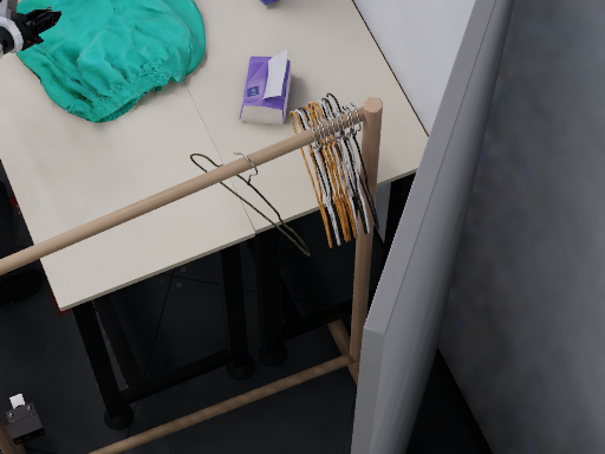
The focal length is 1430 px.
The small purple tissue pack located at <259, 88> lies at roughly 9.3 feet from the camera.
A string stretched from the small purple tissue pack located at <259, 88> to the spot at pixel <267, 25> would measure 0.7 feet.
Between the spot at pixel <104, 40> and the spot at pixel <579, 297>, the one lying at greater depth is the spot at pixel <104, 40>.
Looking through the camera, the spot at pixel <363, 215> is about 8.3 feet away.
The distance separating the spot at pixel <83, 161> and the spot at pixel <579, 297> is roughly 3.4 feet.
